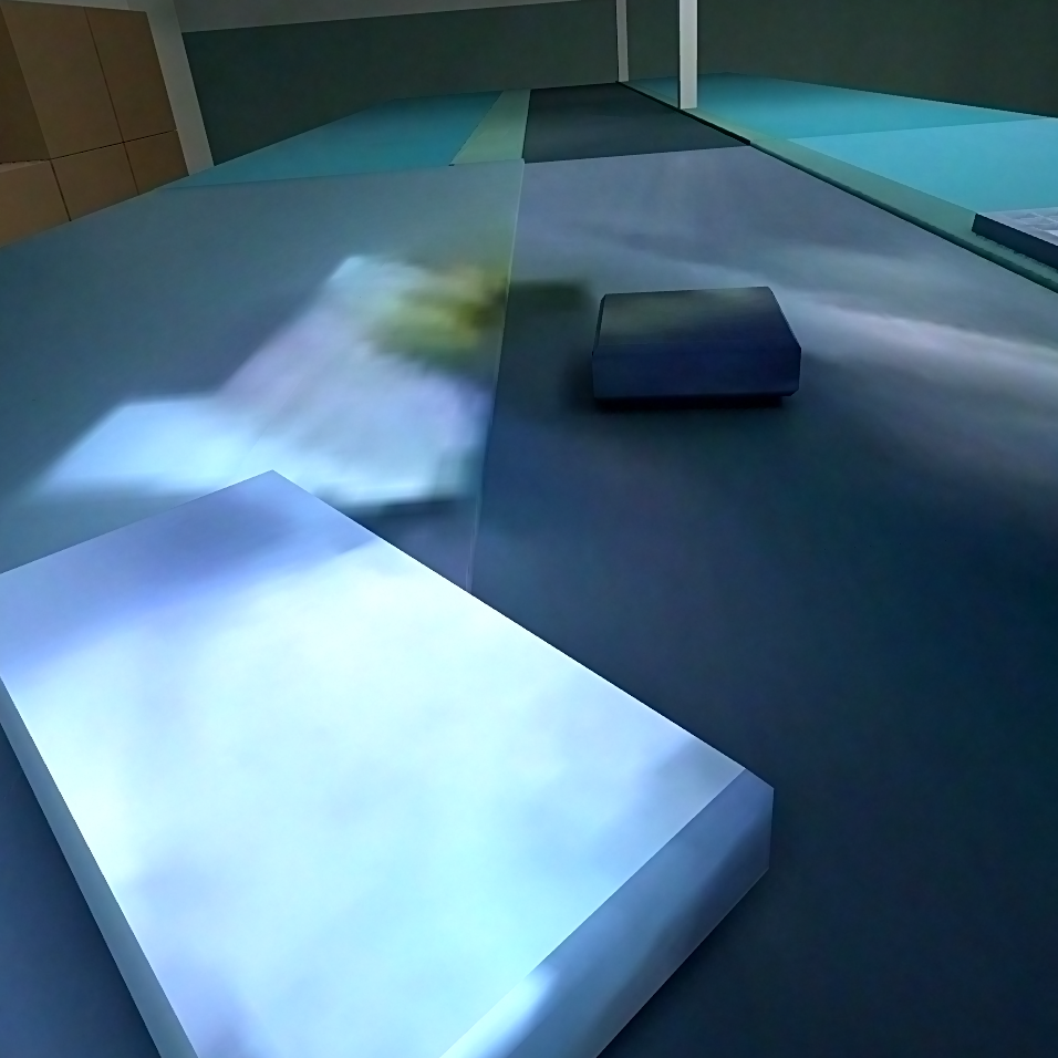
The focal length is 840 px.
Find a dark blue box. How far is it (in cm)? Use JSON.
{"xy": [680, 331], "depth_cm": 37.1}
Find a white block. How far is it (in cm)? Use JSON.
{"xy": [526, 857], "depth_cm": 13.1}
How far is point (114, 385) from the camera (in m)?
0.45
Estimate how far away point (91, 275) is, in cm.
70.3
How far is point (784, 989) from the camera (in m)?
0.15
